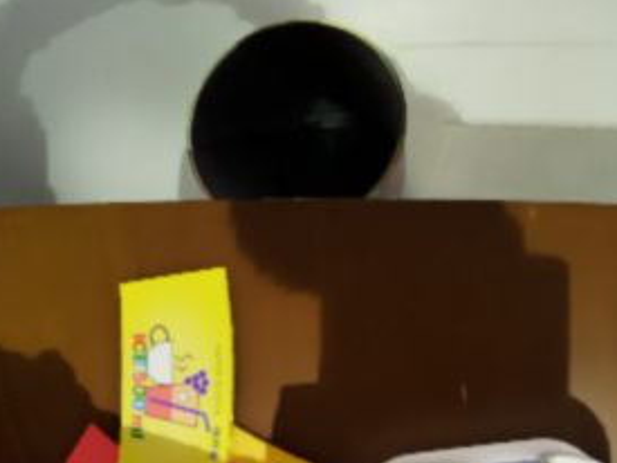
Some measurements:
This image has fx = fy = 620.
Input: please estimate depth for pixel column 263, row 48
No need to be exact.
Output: 73 cm.
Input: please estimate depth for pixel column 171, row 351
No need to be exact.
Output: 29 cm.
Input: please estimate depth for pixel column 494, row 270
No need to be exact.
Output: 27 cm.
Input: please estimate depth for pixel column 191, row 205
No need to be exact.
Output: 31 cm.
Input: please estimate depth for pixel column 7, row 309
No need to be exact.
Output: 33 cm.
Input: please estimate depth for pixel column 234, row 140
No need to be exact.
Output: 81 cm.
